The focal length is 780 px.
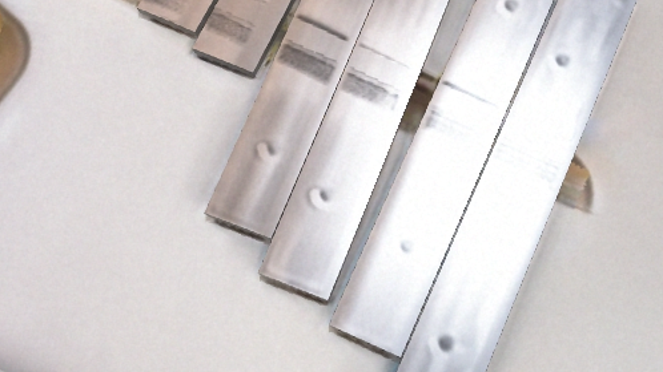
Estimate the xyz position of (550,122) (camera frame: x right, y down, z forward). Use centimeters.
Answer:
(9.6, -2.8, 34.5)

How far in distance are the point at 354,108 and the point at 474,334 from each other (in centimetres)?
11.3

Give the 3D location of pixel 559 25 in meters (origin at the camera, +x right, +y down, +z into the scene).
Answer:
(0.104, -0.073, 0.358)

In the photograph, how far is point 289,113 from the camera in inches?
13.98

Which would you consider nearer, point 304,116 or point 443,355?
point 443,355

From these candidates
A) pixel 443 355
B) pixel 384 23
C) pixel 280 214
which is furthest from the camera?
pixel 384 23

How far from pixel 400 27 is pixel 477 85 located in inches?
1.80

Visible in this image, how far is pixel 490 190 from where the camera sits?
13.30 inches

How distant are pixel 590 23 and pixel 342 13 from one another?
0.371 ft

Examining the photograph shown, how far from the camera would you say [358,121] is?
0.352 metres

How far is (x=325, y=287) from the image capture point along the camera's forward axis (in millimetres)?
331

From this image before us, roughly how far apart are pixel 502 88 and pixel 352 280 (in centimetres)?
11.0

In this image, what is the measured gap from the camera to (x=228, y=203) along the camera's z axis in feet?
1.131

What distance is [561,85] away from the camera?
0.349m

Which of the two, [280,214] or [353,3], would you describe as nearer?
[280,214]

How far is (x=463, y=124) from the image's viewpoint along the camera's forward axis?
348mm

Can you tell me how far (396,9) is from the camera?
0.367m
